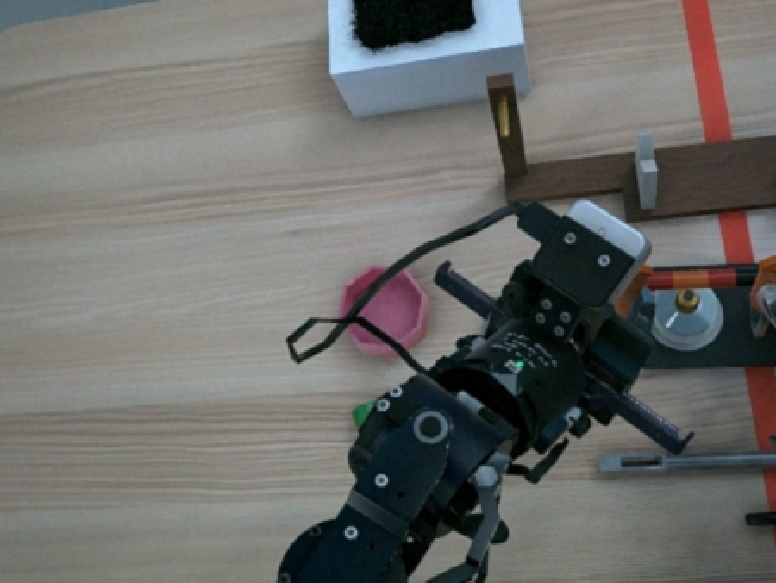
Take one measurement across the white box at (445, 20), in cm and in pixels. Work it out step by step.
Actual size ~ 15.4 cm
Endpoints: (327, 38), (520, 10)
Apparent size = sqrt((520 - 327)**2 + (38 - 10)**2) = 195 px
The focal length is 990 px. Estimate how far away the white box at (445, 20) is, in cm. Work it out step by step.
Distance from the camera = focal length * actual size / apparent size = 990 * 15.4 / 195 = 78.2 cm
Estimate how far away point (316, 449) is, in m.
0.764
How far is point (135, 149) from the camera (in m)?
0.901
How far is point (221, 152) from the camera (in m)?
0.879
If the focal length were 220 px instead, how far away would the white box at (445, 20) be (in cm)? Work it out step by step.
Distance from the camera = focal length * actual size / apparent size = 220 * 15.4 / 195 = 17.4 cm
